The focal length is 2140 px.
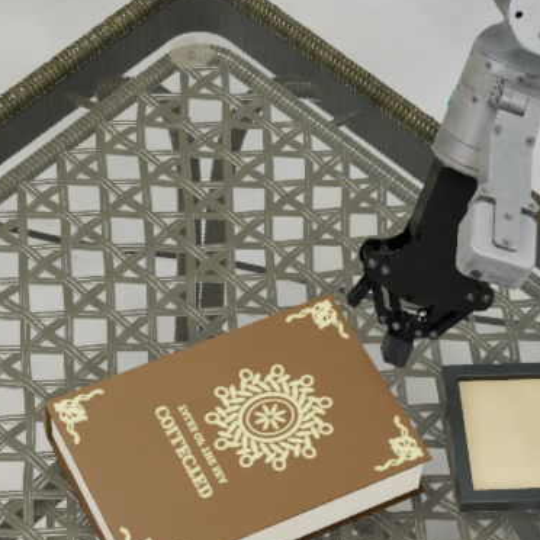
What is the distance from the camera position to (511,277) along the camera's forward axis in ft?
4.114

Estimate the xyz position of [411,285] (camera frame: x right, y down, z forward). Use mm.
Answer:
(92, 10, 1386)

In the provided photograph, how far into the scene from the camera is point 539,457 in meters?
1.476

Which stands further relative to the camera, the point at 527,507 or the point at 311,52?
the point at 311,52

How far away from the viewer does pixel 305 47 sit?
5.588 ft

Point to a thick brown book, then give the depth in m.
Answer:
(219, 497), 1.401 m

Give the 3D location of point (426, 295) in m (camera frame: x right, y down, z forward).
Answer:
(0.101, 0.016, 1.389)

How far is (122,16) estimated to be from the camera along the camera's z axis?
1709mm

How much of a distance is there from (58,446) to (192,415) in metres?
0.099

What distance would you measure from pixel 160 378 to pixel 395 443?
6.51 inches

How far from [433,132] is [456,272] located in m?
0.289

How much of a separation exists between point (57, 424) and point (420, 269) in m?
0.264

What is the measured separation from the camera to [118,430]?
1427 mm

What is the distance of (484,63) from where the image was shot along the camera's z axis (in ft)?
4.352

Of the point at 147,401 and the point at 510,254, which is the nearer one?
the point at 510,254

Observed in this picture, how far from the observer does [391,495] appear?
1.452 m

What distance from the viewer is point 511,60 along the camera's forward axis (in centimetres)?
131.6
